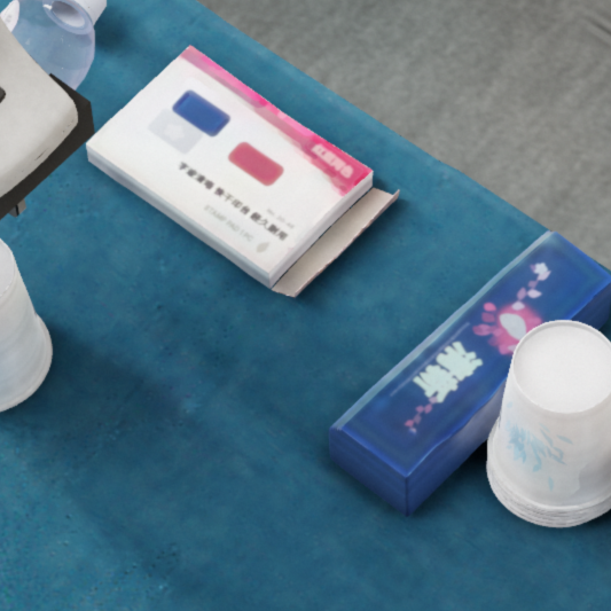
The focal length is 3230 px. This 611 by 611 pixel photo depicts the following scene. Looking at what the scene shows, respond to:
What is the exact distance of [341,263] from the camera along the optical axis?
1.727 meters

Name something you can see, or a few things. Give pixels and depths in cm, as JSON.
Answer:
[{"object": "dark blue patterned box", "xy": [410, 410], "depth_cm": 163.0}]

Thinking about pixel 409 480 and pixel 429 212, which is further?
pixel 429 212

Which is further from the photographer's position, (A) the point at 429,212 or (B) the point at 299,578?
(A) the point at 429,212

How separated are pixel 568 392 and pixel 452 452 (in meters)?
0.092

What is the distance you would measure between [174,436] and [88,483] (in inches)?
2.02

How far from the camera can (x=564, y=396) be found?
1.571 m

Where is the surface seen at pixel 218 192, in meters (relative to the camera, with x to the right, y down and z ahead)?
(-0.047, -0.061, 1.732)

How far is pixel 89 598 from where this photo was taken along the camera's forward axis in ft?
5.341

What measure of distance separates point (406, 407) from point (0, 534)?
21.7 centimetres

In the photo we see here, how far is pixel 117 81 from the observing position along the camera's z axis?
1.792 meters

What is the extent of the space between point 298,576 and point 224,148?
0.831 feet

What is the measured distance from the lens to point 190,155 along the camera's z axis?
1.745 meters

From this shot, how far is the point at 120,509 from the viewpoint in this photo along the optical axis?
165.4cm

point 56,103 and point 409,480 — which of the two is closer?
point 56,103

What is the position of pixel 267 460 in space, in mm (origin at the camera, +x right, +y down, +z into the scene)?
(-20, 80, 1666)

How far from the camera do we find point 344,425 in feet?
5.337

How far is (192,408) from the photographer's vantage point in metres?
1.683
